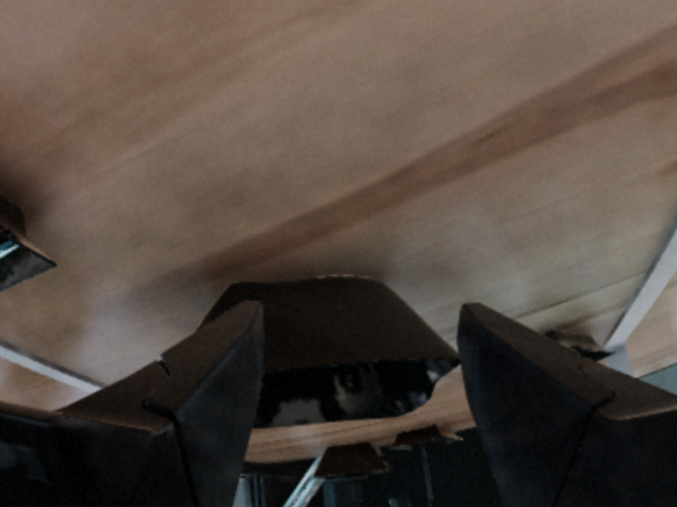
Estimate the camera's range to the black dish at 345,462. Answer: 51.5 cm
Compared with the spot at 283,67, is the spot at 0,288 closer to the camera? Answer: no
what is distance of the spot at 537,439 to the camera Answer: 6.9 cm
What's the camera's distance to the spot at 422,421? Answer: 44.5 cm
Depth to the spot at 28,275, please. Answer: 10.7 cm
Check whether the distance from the camera to the spot at 322,259 exceeds 9 cm. Answer: yes
Please verify whether the lens is less than 4 cm from the spot at 141,41. Answer: no
